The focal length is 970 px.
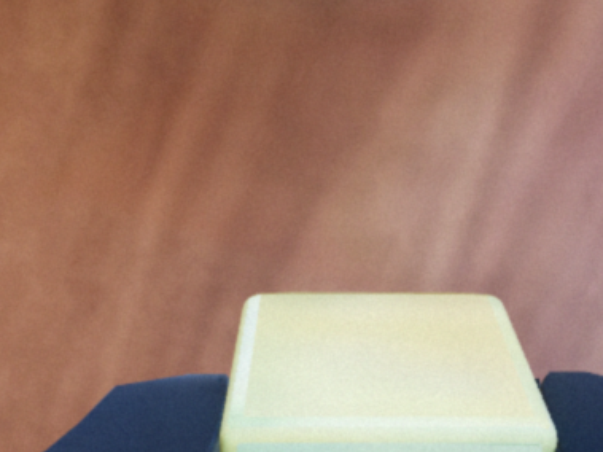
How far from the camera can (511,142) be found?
0.498 ft

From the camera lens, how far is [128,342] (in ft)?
0.542

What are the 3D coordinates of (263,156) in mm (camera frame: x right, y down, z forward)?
(-6, -11, 153)

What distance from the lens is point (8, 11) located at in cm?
14.6

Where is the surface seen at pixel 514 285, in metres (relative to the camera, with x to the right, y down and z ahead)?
(0.035, 0.010, 0.161)

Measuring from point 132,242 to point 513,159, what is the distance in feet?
0.205

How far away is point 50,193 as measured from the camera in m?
0.156

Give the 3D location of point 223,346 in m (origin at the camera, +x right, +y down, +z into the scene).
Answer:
(-0.013, 0.020, 0.165)

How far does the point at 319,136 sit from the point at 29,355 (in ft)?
0.206

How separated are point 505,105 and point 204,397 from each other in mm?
79

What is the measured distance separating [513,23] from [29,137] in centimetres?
7.6

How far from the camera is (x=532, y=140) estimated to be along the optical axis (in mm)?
152

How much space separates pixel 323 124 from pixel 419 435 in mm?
78

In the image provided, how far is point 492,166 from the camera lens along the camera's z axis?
0.153 m

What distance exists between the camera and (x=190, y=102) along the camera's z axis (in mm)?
150

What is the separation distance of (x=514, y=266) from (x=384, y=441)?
0.083 metres

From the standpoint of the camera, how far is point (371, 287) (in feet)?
0.528

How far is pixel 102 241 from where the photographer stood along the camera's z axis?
0.521 ft
